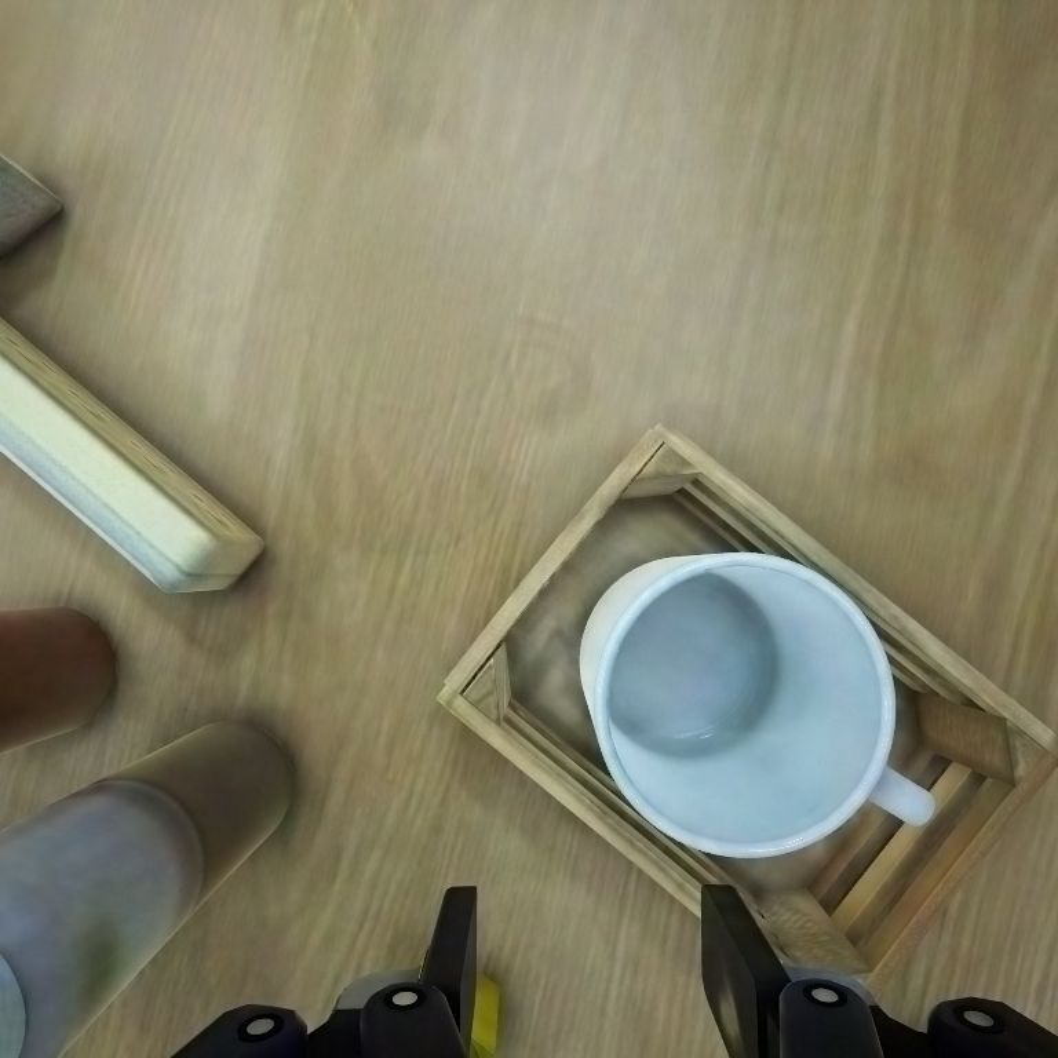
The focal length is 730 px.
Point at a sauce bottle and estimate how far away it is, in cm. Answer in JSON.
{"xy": [80, 886], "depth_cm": 15.6}
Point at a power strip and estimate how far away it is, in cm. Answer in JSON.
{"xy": [36, 400], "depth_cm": 23.4}
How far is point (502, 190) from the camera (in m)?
0.288
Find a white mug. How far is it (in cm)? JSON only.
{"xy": [732, 666], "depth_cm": 27.0}
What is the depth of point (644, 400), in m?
0.284
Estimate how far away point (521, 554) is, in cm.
28.2
